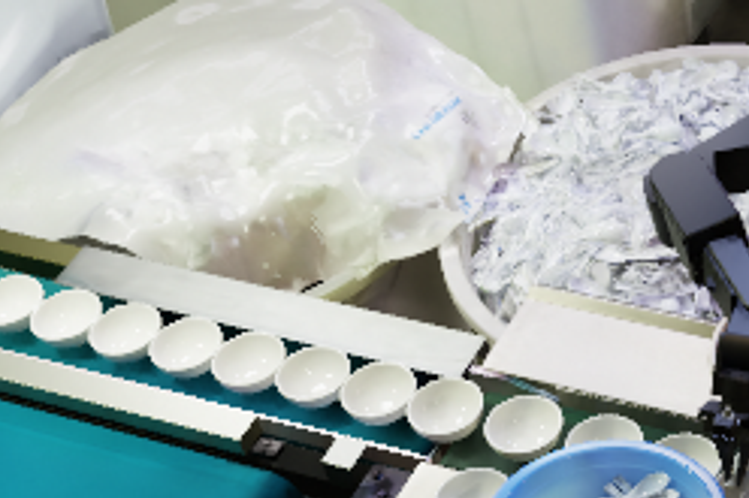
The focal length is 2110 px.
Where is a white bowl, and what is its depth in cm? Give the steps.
Position in the image: (460, 399)
Opposite edges: (408, 410), (482, 410)
Apparent size = 482 - 408 = 74 px
Actual size ≈ 11.2 cm
Distance = focal length * actual size / apparent size = 2110 * 11.2 / 74 = 319.4 cm
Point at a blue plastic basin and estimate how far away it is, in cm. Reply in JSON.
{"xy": [635, 463], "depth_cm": 293.6}
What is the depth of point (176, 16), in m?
4.108
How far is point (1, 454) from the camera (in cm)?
330.9
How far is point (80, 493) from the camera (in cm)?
323.0
